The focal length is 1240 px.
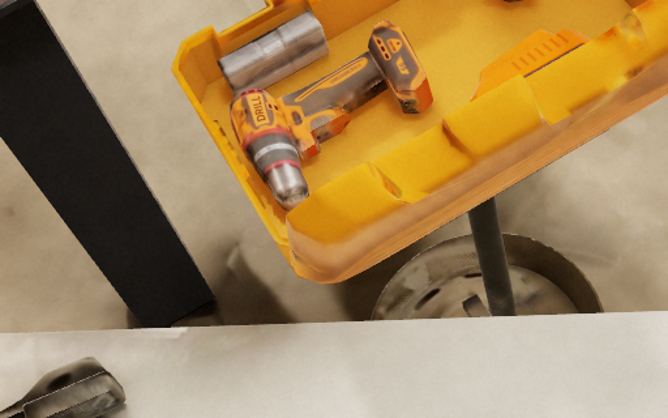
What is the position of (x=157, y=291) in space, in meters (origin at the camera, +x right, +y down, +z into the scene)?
(-0.305, 0.143, 2.138)

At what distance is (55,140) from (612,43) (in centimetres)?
101.9

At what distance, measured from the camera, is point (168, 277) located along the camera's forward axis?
2.125 metres

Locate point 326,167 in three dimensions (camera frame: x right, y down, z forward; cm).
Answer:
(-0.8, -4.5, 136.8)

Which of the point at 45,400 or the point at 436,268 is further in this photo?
the point at 436,268

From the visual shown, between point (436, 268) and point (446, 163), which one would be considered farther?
point (436, 268)

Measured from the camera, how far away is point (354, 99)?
1.366m

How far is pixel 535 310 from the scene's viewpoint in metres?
2.005

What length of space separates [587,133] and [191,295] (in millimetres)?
1178

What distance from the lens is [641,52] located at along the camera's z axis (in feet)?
3.043

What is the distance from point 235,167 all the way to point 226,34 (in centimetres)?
18.4

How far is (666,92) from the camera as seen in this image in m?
1.189

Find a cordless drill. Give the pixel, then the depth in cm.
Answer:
(265, 136), 133.6 cm

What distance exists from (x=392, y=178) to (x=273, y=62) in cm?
53.2

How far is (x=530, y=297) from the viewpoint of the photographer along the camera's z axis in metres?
2.020

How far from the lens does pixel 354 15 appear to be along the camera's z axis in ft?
4.768

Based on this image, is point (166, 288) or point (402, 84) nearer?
point (402, 84)

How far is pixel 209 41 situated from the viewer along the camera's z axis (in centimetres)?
141.5
